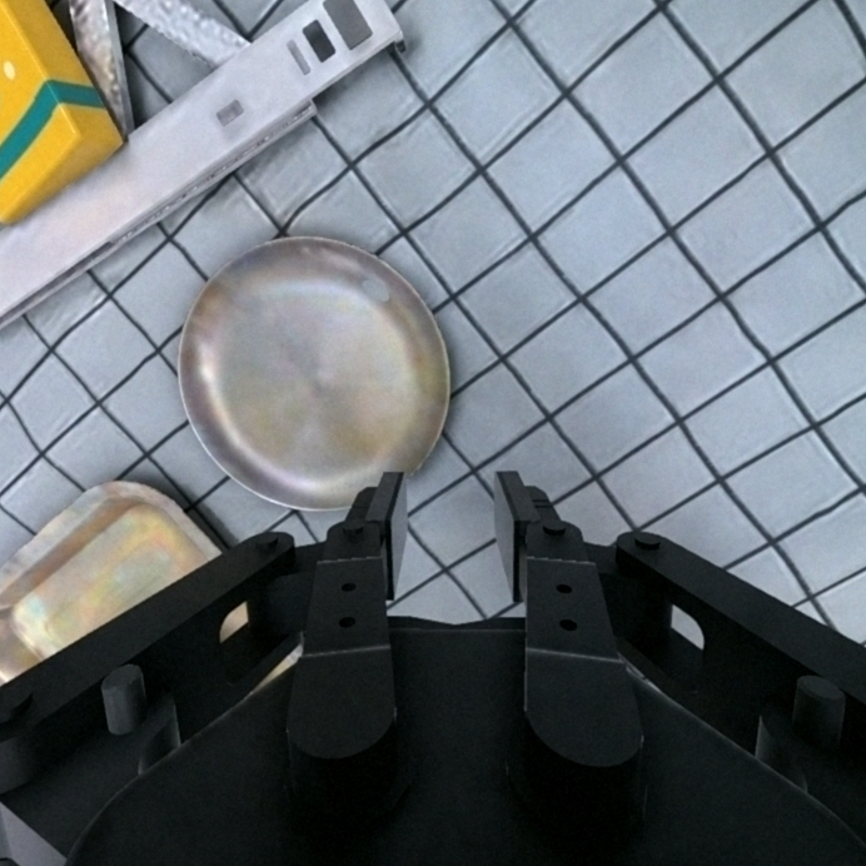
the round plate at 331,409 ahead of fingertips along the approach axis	10 cm
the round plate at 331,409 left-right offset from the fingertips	Left by 6 cm
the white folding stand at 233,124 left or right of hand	Left
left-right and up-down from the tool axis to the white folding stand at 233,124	Left by 10 cm and up by 14 cm
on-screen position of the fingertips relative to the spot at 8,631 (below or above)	Above
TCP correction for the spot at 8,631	Left by 27 cm and down by 14 cm
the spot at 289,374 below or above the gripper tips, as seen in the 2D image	Above
